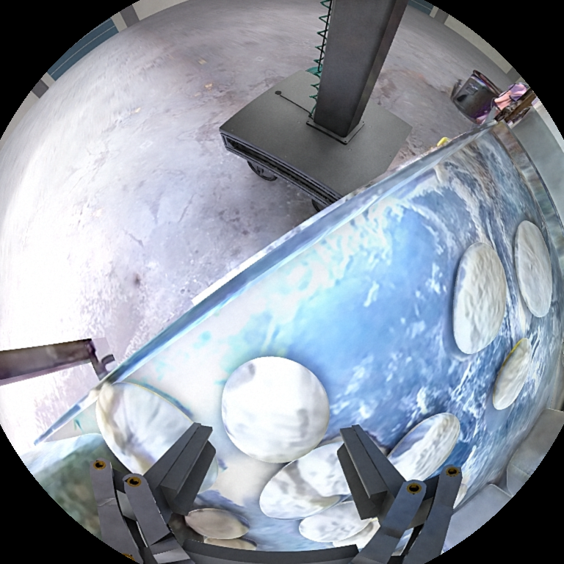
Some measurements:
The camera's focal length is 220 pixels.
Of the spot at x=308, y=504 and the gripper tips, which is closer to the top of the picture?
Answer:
the gripper tips
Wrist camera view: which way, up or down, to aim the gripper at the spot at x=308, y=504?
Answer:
down
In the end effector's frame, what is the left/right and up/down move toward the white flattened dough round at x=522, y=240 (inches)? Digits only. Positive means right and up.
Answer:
+12.3, +6.0
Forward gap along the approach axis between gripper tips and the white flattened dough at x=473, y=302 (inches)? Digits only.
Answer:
0.8
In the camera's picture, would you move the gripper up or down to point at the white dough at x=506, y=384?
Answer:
down
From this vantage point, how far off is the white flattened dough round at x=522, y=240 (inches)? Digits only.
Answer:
6.0
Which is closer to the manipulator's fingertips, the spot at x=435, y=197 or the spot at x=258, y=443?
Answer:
spot at x=258, y=443
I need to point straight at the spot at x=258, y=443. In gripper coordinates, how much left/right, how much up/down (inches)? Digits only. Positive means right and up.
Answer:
-0.5, -0.6
